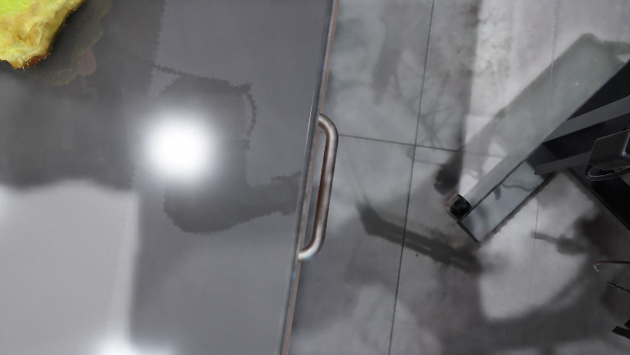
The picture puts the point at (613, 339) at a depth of 1.11 metres.
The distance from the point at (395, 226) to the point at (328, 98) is 0.34 metres.
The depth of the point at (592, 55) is 1.18 metres.
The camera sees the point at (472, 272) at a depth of 1.13 metres.
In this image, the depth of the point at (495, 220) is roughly 1.04 metres.
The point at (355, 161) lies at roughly 1.16 metres from the camera.
